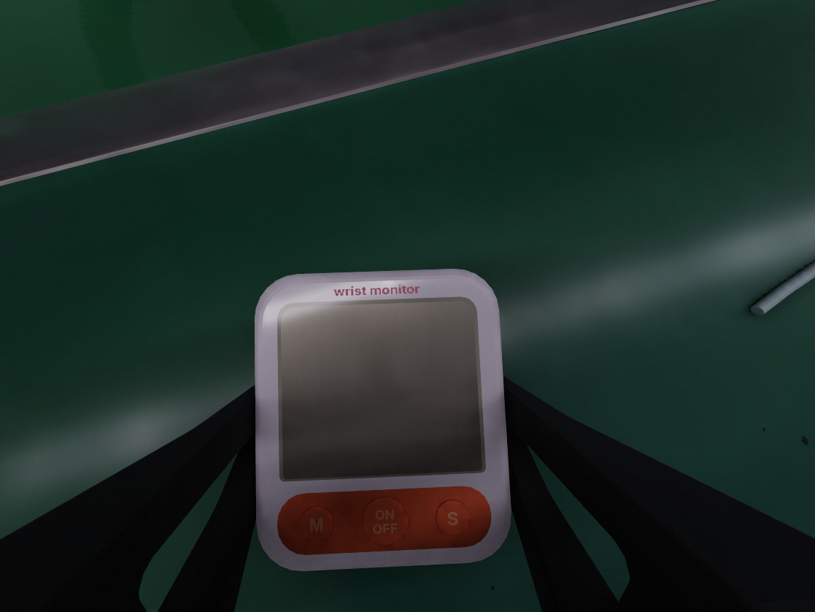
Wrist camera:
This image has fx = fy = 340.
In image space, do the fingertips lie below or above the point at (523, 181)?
below

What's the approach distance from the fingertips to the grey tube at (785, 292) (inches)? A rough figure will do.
2 inches

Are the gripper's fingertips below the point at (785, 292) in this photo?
yes

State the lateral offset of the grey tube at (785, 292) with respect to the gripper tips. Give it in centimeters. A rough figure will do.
right 20 centimeters

